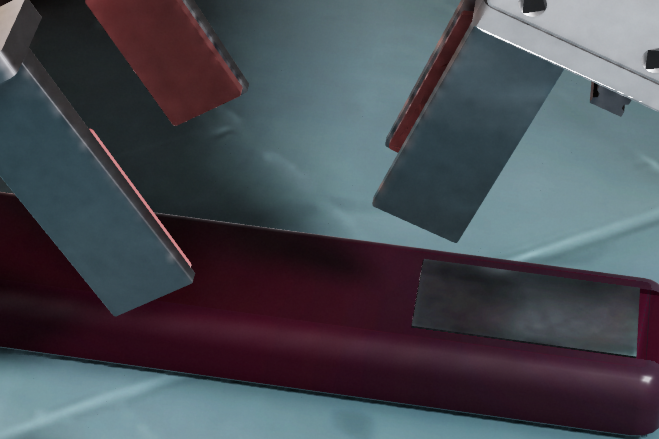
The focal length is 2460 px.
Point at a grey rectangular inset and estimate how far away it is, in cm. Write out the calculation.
Location: (595, 321)
Endpoints: (417, 292), (637, 323)
Apparent size = √((637 − 417)² + (323 − 292)²) = 222 px
Real size ≈ 5.5 cm
Distance = focal length × real size ÷ apparent size = 2460 × 5.5 ÷ 222 = 60.9 cm
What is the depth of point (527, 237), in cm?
66.7
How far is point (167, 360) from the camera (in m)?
0.606
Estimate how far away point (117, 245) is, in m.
0.561
